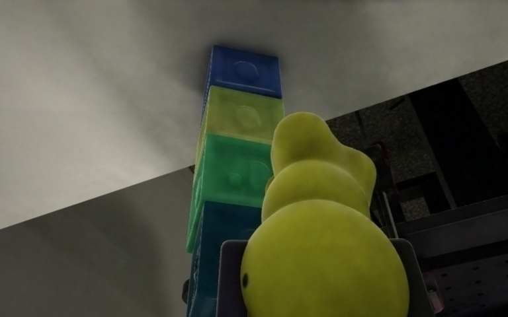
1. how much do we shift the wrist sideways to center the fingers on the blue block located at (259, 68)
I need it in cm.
Left by 1.0 centimetres
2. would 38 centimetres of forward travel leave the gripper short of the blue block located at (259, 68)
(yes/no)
No
